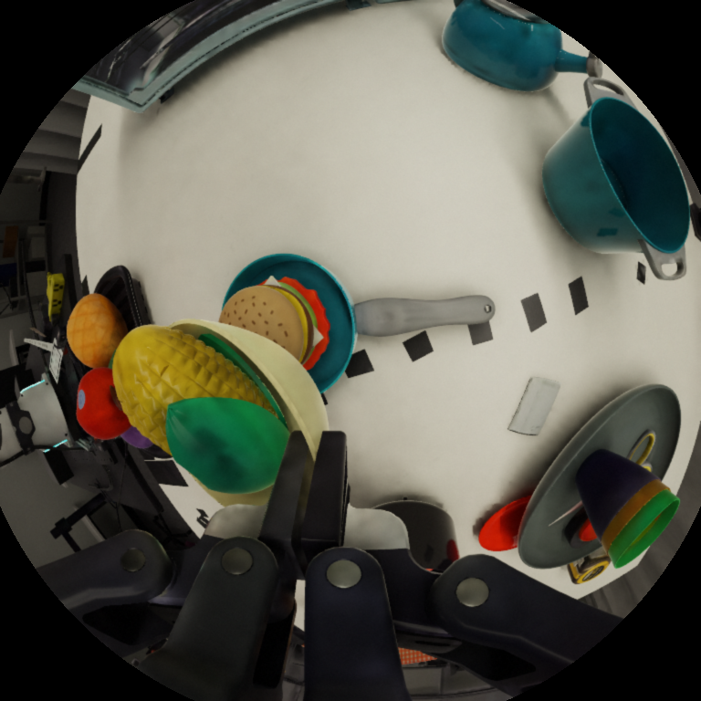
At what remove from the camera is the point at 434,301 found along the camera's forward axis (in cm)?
16.7

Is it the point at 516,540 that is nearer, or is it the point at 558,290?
the point at 558,290

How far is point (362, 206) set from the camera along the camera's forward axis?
0.183 m

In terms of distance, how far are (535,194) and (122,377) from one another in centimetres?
26.8

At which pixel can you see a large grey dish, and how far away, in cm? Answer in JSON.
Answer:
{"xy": [632, 415], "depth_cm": 15.5}

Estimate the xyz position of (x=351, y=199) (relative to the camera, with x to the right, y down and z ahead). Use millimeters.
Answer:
(1, -118, 183)

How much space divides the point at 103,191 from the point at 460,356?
1.816 feet

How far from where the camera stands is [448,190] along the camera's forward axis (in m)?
0.166

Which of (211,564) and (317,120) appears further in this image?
(317,120)

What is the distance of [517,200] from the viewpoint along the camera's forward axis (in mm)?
155

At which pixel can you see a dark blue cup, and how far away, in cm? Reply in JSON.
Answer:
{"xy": [597, 485], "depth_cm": 13.7}

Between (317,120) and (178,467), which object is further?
(178,467)

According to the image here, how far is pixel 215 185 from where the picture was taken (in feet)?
0.660

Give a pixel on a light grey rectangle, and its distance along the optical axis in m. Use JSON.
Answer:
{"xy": [529, 406], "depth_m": 0.188}

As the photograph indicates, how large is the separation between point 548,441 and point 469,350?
0.130 m

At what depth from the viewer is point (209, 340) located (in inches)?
3.39

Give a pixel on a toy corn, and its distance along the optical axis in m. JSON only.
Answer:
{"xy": [213, 434], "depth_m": 0.066}

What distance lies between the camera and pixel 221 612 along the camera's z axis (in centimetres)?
2.0

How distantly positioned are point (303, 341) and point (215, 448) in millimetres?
105

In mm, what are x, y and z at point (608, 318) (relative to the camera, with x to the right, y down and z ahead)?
(231, -29, 155)

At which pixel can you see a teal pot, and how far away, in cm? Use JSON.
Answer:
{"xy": [603, 196], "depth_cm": 8.4}

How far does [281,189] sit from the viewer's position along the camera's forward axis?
191mm
